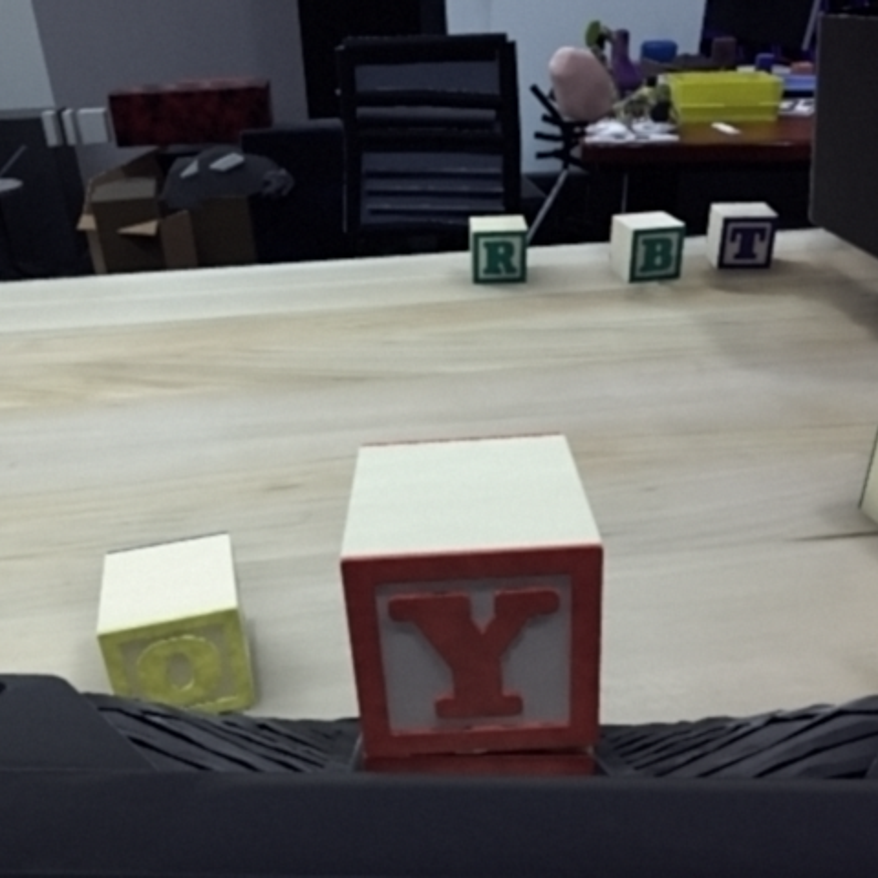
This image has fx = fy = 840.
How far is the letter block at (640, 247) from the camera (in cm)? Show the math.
Real size ≈ 3.9 cm
Endpoints: (610, 247), (683, 247)
Size in pixels = 683 - 610 = 73 px
Depth = focal length · real size / size in pixels = 840 · 3.9 / 73 = 44.9 cm
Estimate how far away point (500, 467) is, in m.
0.110
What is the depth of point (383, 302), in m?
0.439
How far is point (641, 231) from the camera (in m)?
0.438
